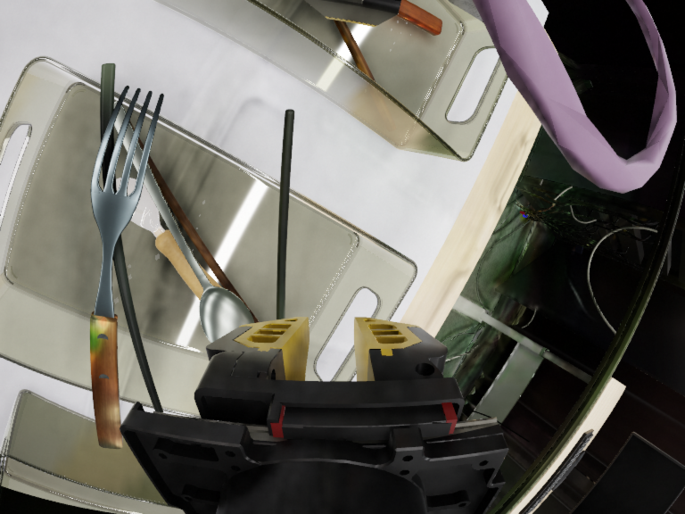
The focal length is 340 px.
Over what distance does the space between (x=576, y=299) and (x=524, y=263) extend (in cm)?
41.9

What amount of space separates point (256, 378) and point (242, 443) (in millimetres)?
21

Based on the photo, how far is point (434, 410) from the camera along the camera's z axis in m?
0.076

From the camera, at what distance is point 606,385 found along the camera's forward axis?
62.3cm

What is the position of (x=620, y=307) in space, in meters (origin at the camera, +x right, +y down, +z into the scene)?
(1.136, 0.206, 1.074)

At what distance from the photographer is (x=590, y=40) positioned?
1.007 m

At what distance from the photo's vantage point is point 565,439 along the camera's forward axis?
2.051 feet

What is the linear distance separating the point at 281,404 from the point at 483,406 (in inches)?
59.61

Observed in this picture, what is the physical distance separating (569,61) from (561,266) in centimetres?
95.3

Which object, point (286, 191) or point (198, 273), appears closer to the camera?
point (286, 191)

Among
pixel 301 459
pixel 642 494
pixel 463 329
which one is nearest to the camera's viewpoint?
pixel 301 459

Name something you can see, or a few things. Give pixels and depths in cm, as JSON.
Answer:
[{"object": "black chopstick", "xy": [286, 146], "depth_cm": 14.5}, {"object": "fork", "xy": [115, 210], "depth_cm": 11.8}, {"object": "steel spoon", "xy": [233, 310], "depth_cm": 23.3}, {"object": "knife", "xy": [416, 12], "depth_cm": 22.6}]

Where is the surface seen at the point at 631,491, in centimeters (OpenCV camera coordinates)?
(100.5, 81.3, 68.5)

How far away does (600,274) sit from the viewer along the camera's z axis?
1.291m

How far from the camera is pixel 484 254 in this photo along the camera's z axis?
1405 millimetres

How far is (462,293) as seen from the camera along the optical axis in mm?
1410

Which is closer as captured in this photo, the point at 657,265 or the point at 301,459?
the point at 301,459

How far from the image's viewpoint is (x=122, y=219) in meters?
0.122
